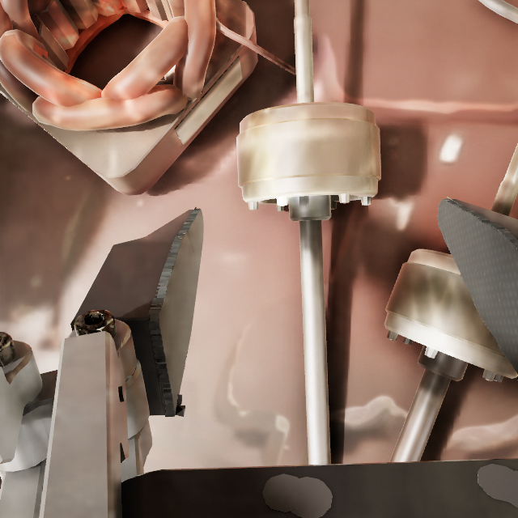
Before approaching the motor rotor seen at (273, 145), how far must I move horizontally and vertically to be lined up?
left: 0.4 inches, up: 0.4 inches
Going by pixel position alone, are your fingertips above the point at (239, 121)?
no
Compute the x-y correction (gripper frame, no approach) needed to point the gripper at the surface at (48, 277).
left: 3.7 inches, down: 1.7 inches
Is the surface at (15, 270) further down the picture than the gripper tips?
yes
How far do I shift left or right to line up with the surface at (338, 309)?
right: 0.5 inches
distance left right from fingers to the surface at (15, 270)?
left: 4.2 inches
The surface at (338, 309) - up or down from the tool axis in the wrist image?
down
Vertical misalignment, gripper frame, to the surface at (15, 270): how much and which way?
down: 1.7 inches
